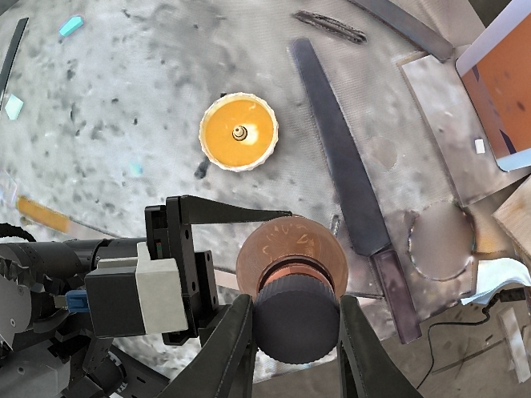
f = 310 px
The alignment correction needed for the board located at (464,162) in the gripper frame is 22 centimeters to the right and 10 centimeters down.
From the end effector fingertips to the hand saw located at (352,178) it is 30 centimeters.
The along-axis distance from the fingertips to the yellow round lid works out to 30 centimeters.
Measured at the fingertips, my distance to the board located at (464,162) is 37 centimeters.
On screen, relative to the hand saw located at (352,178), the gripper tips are lower.
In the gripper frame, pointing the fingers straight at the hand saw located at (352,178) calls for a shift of 6 centimeters to the right and 12 centimeters down.
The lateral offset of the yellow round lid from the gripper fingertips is 9 centimeters to the left.
